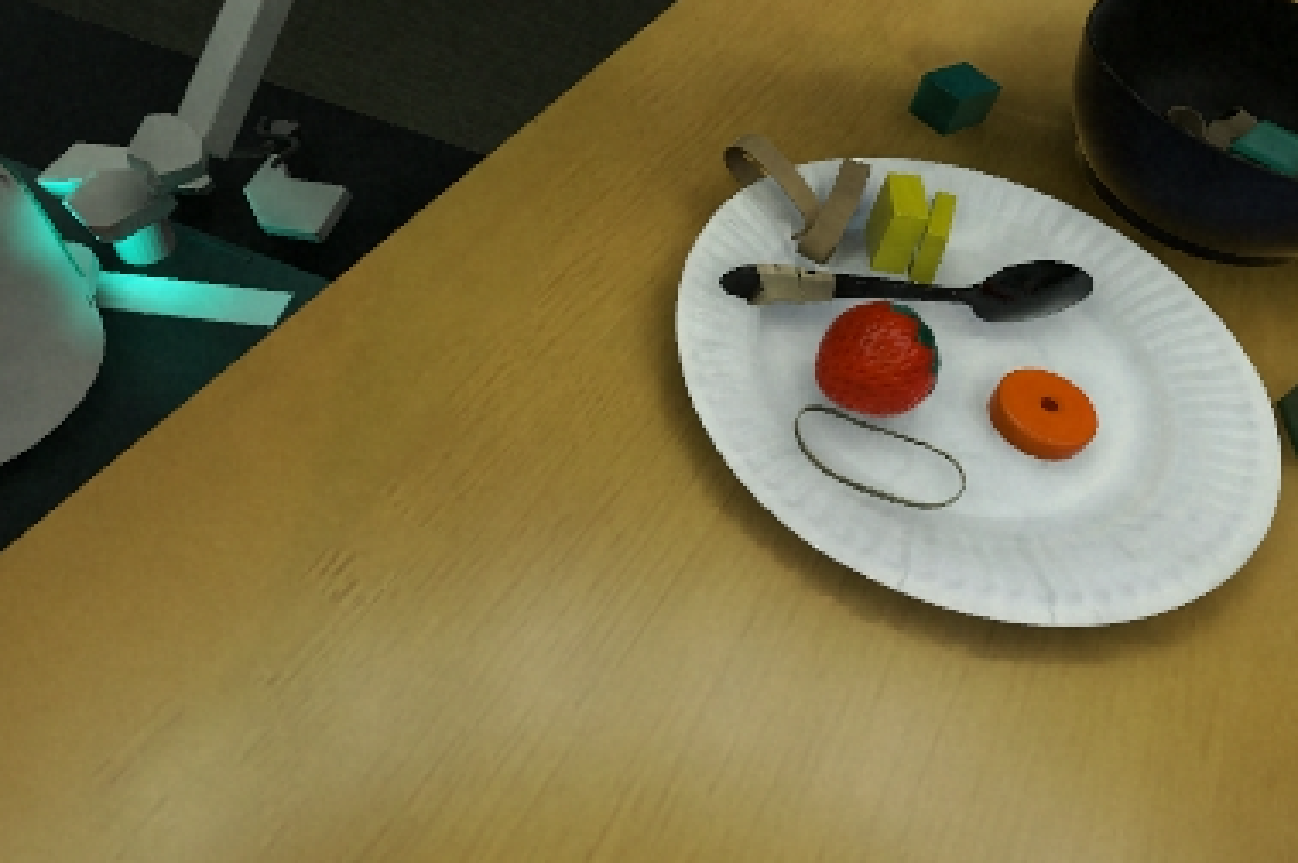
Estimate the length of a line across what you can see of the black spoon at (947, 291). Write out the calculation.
Actual size ≈ 15.0 cm
Endpoints: (726, 291), (1092, 291)
Apparent size = 1092 − 726 = 366 px
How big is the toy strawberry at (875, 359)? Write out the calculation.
Actual size ≈ 4.3 cm
Endpoints: (815, 359), (941, 359)
Apparent size = 941 − 815 = 126 px
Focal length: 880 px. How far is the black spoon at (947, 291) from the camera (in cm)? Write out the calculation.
Distance from the camera = focal length × actual size / apparent size = 880 × 15.0 / 366 = 36.1 cm
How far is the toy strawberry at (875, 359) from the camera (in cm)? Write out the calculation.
Distance from the camera = focal length × actual size / apparent size = 880 × 4.3 / 126 = 30.0 cm
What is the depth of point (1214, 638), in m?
0.282
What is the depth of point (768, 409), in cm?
32.2
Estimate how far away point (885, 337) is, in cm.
30.0
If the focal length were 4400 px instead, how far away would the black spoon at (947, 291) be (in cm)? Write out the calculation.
Distance from the camera = focal length × actual size / apparent size = 4400 × 15.0 / 366 = 180.3 cm
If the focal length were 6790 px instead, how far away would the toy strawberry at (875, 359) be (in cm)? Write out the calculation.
Distance from the camera = focal length × actual size / apparent size = 6790 × 4.3 / 126 = 231.7 cm
